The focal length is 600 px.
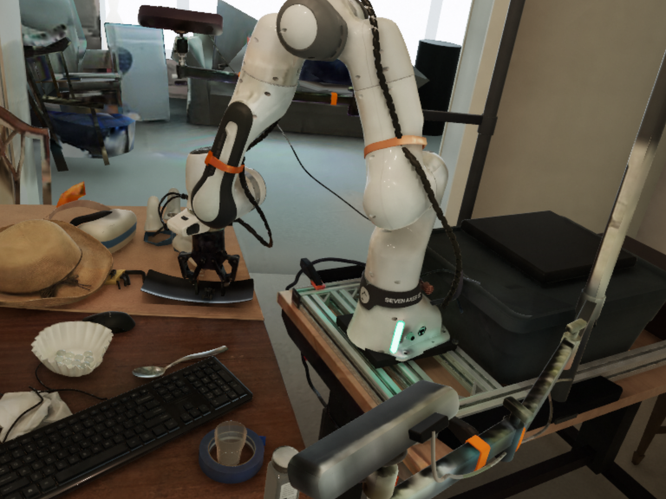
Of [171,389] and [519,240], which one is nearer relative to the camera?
[171,389]

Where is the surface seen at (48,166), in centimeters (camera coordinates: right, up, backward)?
(-98.6, 28.7, -209.7)

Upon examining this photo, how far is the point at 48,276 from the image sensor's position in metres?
1.334

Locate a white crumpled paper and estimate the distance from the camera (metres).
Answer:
(21, 400), 1.035 metres

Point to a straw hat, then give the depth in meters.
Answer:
[14, 255], 1.294 meters

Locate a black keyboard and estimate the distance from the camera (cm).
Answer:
(8, 469), 90.8 cm

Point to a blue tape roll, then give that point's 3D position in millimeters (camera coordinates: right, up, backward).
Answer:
[225,472], at (-174, -360, -955)

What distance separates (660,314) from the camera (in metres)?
1.475

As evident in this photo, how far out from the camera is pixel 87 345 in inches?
48.24

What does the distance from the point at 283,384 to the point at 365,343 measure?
0.187m

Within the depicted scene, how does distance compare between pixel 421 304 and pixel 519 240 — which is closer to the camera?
pixel 421 304

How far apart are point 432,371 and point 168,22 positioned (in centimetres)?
92.1

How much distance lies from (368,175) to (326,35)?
0.239 metres

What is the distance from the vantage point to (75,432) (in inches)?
39.07

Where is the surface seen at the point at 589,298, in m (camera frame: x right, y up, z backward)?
(0.452, -0.087, -1.050)

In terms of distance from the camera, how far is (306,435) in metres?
2.145

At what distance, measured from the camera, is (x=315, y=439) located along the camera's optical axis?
2.131 m

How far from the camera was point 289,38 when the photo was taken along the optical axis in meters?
1.002

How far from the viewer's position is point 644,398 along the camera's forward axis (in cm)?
130.2

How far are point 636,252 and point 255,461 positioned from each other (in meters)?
1.308

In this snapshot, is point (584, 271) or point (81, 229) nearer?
point (584, 271)
